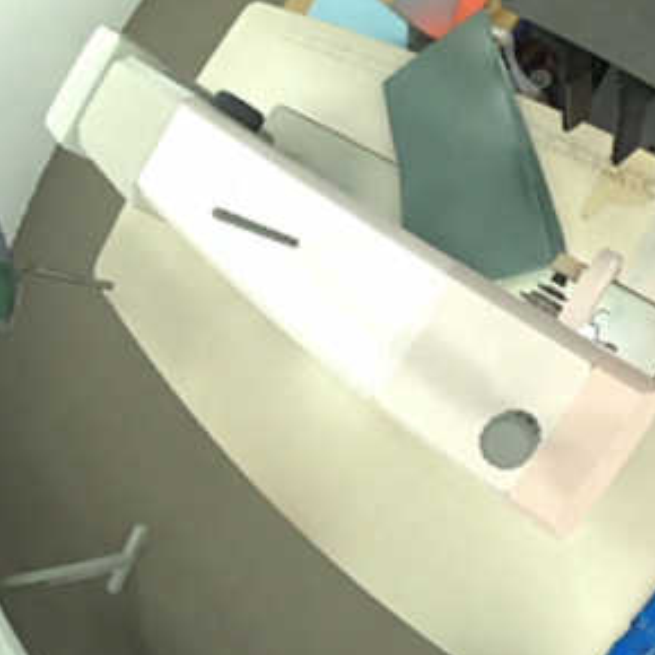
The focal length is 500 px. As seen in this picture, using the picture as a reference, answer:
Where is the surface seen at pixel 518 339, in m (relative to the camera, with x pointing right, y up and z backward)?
(0.069, -0.006, -0.175)

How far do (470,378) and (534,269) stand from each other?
26.5cm

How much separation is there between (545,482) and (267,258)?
0.15 metres

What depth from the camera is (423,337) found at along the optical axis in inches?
7.64

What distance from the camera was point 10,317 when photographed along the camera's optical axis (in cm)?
48.4

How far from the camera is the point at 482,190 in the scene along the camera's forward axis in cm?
42.8

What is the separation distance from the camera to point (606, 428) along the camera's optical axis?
0.16 metres

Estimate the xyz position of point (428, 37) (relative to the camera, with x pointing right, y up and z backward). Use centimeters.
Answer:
(15.7, 47.3, -71.0)

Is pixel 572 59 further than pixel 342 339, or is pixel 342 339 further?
pixel 572 59

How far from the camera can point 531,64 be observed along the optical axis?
3.117 feet

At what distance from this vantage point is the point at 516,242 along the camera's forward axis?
0.41 meters

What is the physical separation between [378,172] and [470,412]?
0.37 meters

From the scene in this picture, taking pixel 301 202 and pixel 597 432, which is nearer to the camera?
pixel 597 432

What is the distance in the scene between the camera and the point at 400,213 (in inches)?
18.89

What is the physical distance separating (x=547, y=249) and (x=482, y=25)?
0.25 m

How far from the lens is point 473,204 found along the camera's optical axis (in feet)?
1.42

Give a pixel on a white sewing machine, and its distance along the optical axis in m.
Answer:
(545, 412), 0.169 m

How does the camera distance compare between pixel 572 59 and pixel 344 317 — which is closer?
pixel 344 317
